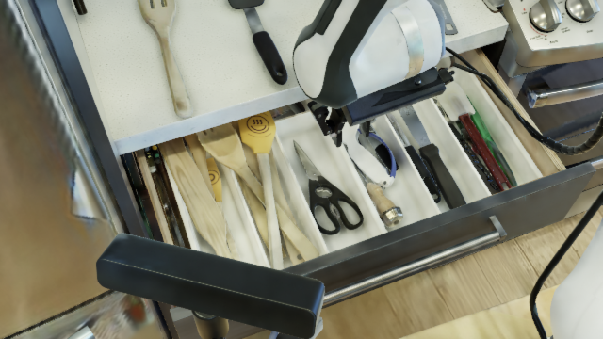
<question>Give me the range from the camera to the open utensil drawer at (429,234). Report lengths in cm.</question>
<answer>101.5</answer>
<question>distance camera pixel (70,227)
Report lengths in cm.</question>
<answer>77.6</answer>
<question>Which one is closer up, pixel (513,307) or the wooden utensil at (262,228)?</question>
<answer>pixel (513,307)</answer>
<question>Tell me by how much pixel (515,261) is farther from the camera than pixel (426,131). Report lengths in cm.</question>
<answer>69.8</answer>
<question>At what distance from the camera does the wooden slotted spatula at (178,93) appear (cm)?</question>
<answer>106.2</answer>
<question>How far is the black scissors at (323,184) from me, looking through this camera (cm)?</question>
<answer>115.6</answer>
